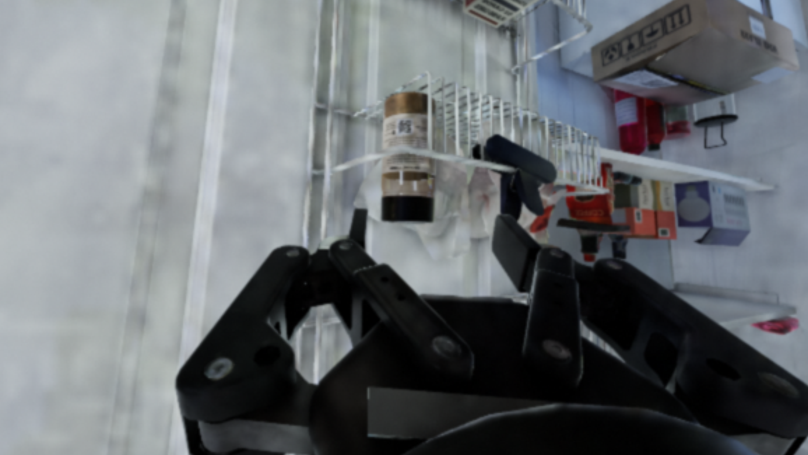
Q1. Along the approach axis, how far is the black clip near x=513, y=195 ahead of the jaws?
A1. 9.1 cm

Q2. Along the approach axis, how far is the spot at pixel x=91, y=193 ahead of the jaws?
A2. 4.1 cm

Q3. Along the approach axis, how far is the spot at pixel x=417, y=165 ahead of the jaws?
A3. 7.3 cm

